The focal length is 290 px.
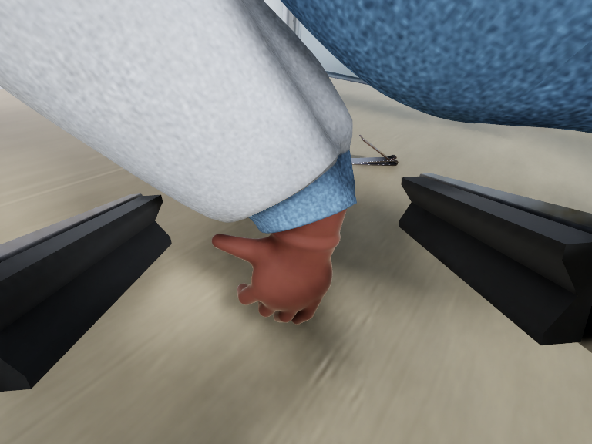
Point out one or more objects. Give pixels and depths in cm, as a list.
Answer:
- nail clipper (361,161): 32.8 cm

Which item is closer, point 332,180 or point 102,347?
point 332,180

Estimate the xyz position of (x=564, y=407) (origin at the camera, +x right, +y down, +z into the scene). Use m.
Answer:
(0.123, 0.085, 0.131)

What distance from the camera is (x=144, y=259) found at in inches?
3.64

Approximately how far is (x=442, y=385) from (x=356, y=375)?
0.041 metres

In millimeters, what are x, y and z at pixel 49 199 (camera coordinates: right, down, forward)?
(-202, -19, 234)

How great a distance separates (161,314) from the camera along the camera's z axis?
6.11 inches

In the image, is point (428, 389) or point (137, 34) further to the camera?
point (428, 389)

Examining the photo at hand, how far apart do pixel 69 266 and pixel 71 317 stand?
11mm

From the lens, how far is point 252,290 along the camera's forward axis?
0.399 ft

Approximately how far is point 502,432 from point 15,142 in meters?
0.478

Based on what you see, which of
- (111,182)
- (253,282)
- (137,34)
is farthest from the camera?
(111,182)

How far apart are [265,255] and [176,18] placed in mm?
80

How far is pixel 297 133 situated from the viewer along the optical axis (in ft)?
0.265

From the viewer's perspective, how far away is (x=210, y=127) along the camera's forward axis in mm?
71

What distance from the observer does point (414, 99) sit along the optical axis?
6.8 cm

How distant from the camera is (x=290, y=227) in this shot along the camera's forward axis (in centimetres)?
10.2

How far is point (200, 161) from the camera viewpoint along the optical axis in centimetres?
7.6
